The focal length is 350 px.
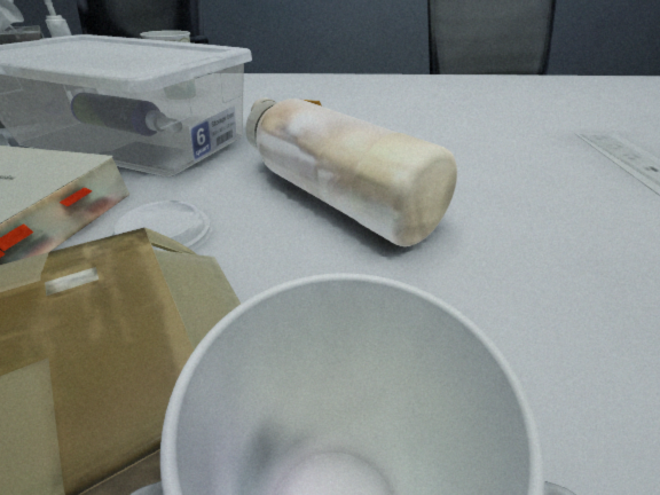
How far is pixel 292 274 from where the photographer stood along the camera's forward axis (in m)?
0.292

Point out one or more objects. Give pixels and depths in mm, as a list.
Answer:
- cream flask [362, 165]: 287 mm

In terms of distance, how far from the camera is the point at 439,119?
2.021 feet

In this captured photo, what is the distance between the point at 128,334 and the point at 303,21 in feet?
6.259

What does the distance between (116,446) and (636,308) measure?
33.8cm

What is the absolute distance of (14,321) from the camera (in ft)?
0.584

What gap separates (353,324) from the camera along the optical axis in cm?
12.9

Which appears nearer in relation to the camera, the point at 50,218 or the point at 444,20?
the point at 50,218

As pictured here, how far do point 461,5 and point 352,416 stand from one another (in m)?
1.405

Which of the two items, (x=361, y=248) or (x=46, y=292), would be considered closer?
(x=46, y=292)

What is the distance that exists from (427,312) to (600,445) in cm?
15.4

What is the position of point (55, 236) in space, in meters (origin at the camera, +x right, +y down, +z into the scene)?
(-0.245, -0.010, 0.325)

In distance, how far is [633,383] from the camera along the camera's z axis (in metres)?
0.206

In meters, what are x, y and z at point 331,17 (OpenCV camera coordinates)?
(0.016, -1.115, 1.687)

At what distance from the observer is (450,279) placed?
0.284 m

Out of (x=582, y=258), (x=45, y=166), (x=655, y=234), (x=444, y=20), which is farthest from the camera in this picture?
(x=444, y=20)

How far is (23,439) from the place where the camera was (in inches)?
5.60

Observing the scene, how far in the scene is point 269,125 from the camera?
14.68 inches
